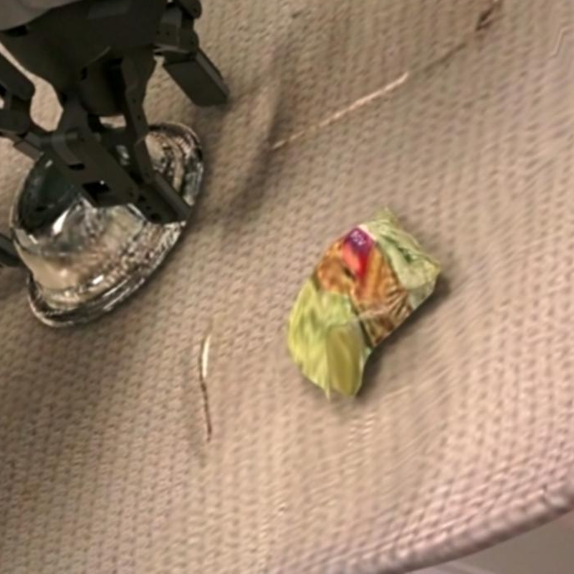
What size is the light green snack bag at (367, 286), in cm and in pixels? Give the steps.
Actual size ~ 8.7 cm
Edge pixels: (303, 373), (407, 233)
Apparent size = sqrt((407 - 303)**2 + (373 - 233)**2) = 174 px
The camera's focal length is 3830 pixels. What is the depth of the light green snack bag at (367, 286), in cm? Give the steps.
Distance = focal length * actual size / apparent size = 3830 * 8.7 / 174 = 191.5 cm
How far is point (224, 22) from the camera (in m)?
2.15
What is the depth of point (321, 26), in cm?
207.8
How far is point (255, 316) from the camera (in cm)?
196.4
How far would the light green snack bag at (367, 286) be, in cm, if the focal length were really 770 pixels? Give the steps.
Distance = focal length * actual size / apparent size = 770 * 8.7 / 174 = 38.5 cm
